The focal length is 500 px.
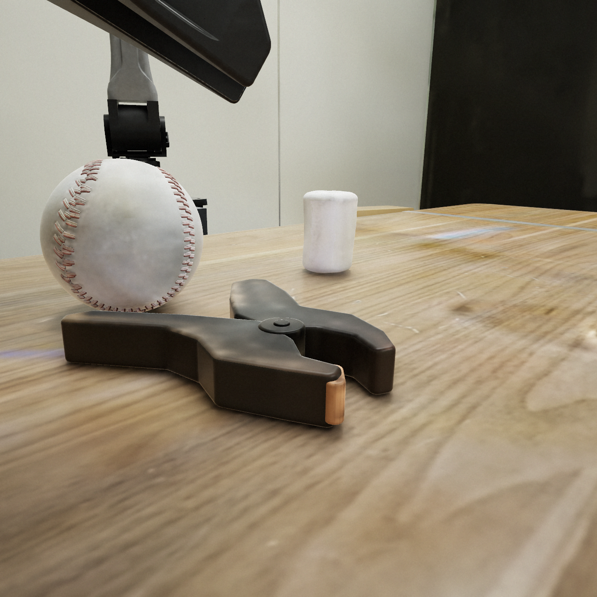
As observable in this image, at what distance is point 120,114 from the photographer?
675 millimetres

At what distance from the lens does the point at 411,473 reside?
0.406 ft

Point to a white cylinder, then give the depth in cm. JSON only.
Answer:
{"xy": [322, 253], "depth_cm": 32.4}

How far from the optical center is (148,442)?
0.136 meters

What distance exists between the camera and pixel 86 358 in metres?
0.183

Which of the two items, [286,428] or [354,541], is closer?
[354,541]

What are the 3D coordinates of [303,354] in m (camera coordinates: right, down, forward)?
(0.002, 0.020, 0.176)

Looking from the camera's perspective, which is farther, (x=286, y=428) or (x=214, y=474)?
(x=286, y=428)

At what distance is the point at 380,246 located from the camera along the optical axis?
44.0cm

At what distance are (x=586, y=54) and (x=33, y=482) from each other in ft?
6.757

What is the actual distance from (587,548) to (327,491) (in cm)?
5.5

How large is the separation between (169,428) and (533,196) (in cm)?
201.3

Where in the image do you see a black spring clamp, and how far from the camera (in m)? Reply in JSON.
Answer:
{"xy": [243, 359], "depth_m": 0.147}

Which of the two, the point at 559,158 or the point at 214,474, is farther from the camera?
the point at 559,158

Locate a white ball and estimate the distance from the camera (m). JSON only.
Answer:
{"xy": [105, 235], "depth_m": 0.202}

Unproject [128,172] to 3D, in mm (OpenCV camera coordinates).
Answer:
(-73, -54, 214)

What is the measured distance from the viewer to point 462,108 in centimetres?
200.6

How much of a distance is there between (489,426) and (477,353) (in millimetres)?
59

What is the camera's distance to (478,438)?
0.458 ft

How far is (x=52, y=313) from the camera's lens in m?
0.244
